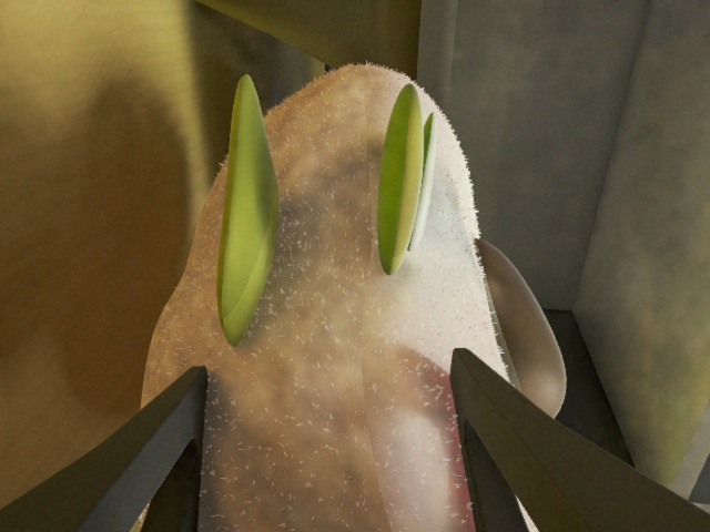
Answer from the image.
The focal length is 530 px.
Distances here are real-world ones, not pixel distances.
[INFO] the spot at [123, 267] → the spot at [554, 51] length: 0.446m
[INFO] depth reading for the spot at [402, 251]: 0.117m
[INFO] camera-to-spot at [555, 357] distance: 0.162m
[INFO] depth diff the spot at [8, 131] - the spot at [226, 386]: 0.046m
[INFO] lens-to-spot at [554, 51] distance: 0.502m
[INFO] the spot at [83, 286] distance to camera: 0.197m
